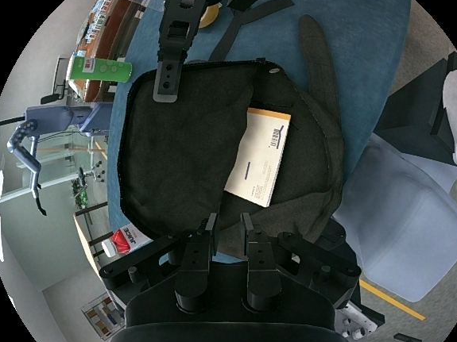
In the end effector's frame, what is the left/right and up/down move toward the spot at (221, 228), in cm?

Aligning the claw with the spot at (221, 228) in the tool frame takes 2.1 centimeters to the left and 9.3 centimeters down.

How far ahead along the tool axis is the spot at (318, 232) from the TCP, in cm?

The spot at (318, 232) is 8.1 centimeters ahead.

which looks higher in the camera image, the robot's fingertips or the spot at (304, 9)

The spot at (304, 9) is higher in the camera image.

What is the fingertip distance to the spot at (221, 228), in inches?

8.4 inches, roughly.

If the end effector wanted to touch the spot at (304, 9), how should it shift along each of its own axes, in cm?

Go 12.2 centimeters to the right, 32.1 centimeters up and 8.7 centimeters forward.

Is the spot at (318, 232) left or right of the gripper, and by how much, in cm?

13.4 centimeters to the right, more or less.

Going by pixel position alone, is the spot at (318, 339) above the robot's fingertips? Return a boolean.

False.

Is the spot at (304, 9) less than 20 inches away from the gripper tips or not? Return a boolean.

true

